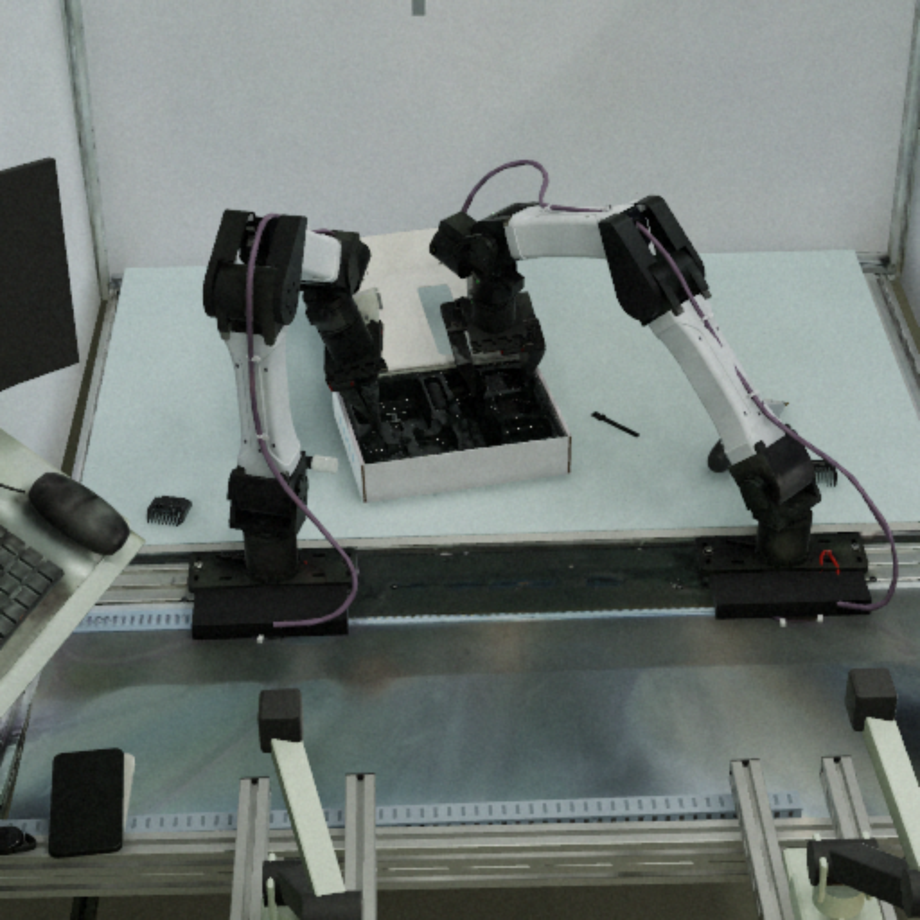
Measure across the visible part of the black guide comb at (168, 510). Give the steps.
Physical span ≈ 5.3 cm
Opposite edges: (147, 509), (188, 512)
Span in pixels = √((188 − 147)² + (512 − 509)²) = 41 px
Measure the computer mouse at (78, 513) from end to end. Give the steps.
Physical span ≈ 10.4 cm
Opposite edges: (33, 483), (124, 544)
Span in pixels = √((124 − 33)² + (544 − 483)²) = 110 px
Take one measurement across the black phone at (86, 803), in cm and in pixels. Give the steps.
Physical span ≈ 7.5 cm
Opposite edges: (50, 803), (123, 803)
Span in pixels = 123 − 50 = 73 px
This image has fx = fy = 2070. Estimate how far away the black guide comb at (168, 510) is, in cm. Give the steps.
Distance from the camera = focal length × physical span ÷ span in pixels = 2070 × 5.3 ÷ 41 = 267.6 cm
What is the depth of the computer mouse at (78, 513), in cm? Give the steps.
Distance from the camera = focal length × physical span ÷ span in pixels = 2070 × 10.4 ÷ 110 = 195.7 cm
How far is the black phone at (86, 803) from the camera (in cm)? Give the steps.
Distance from the camera = focal length × physical span ÷ span in pixels = 2070 × 7.5 ÷ 73 = 212.7 cm
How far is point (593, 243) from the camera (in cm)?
244.5
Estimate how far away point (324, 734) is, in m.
2.264
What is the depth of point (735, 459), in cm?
242.1
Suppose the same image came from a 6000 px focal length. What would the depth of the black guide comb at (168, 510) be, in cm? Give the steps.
Distance from the camera = focal length × physical span ÷ span in pixels = 6000 × 5.3 ÷ 41 = 775.6 cm
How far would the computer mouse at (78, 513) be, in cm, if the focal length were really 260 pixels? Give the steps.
Distance from the camera = focal length × physical span ÷ span in pixels = 260 × 10.4 ÷ 110 = 24.6 cm
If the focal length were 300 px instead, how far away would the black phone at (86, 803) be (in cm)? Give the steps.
Distance from the camera = focal length × physical span ÷ span in pixels = 300 × 7.5 ÷ 73 = 30.8 cm
